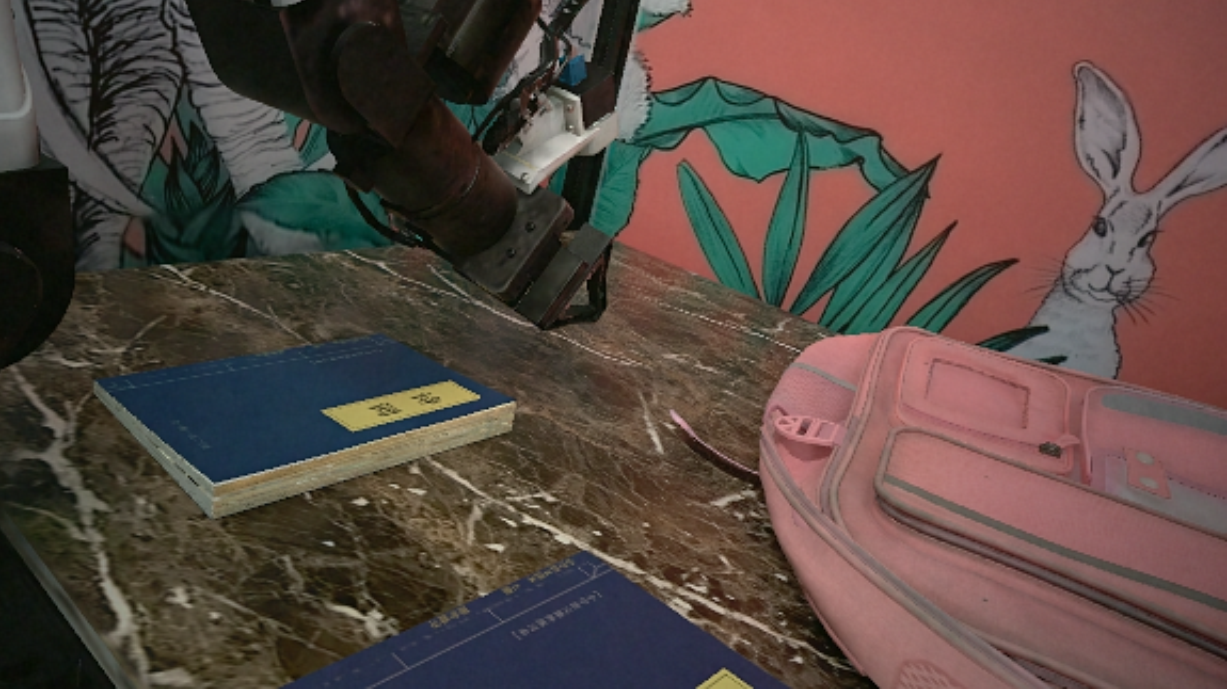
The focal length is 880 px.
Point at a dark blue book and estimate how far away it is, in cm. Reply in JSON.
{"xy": [331, 389], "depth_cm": 49.4}
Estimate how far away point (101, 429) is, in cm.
43.2
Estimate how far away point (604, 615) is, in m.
0.365
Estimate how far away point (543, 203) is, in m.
0.489
